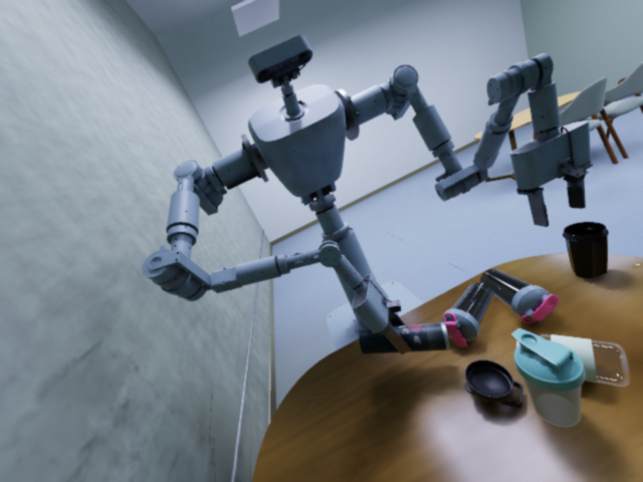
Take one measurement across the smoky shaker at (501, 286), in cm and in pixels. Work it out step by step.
Physical size ≈ 7.3 cm
Opposite edges: (494, 295), (510, 275)
Size in pixels = √((510 - 494)² + (295 - 275)²) = 26 px
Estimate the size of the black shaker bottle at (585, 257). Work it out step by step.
Physical size ≈ 15.9 cm
Opposite edges: (585, 222), (585, 278)
Size in pixels = 278 - 222 = 56 px
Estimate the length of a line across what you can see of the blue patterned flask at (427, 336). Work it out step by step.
Physical size ≈ 10.5 cm
Opposite edges: (404, 339), (449, 335)
Size in pixels = √((449 - 404)² + (339 - 335)²) = 45 px
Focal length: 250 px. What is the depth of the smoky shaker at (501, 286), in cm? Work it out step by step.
Distance from the camera = focal length · physical size / size in pixels = 250 · 7.3 / 26 = 70.2 cm
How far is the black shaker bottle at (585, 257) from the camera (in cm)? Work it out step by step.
Distance from the camera = focal length · physical size / size in pixels = 250 · 15.9 / 56 = 71.0 cm
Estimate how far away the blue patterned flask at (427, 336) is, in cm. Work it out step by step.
Distance from the camera = focal length · physical size / size in pixels = 250 · 10.5 / 45 = 58.3 cm
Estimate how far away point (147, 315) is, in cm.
89.2
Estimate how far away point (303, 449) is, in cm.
63.2
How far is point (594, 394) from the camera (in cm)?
49.1
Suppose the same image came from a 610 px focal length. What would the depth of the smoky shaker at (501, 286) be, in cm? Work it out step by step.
Distance from the camera = focal length · physical size / size in pixels = 610 · 7.3 / 26 = 171.3 cm
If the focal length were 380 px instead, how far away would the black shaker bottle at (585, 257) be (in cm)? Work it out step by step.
Distance from the camera = focal length · physical size / size in pixels = 380 · 15.9 / 56 = 107.9 cm
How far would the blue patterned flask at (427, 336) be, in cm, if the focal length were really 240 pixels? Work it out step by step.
Distance from the camera = focal length · physical size / size in pixels = 240 · 10.5 / 45 = 56.0 cm
